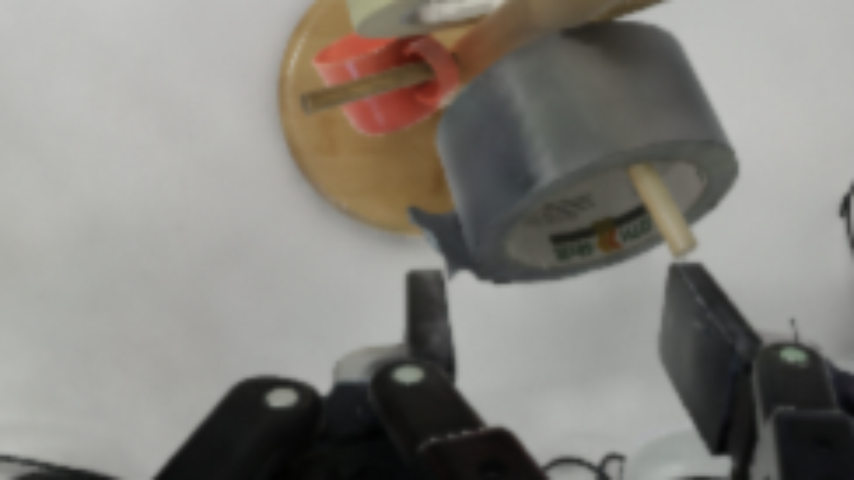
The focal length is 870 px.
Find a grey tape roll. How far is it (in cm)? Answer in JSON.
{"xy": [645, 103], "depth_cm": 26.5}
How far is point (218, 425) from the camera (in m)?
0.110
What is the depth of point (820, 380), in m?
0.113
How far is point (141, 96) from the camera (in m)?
0.488
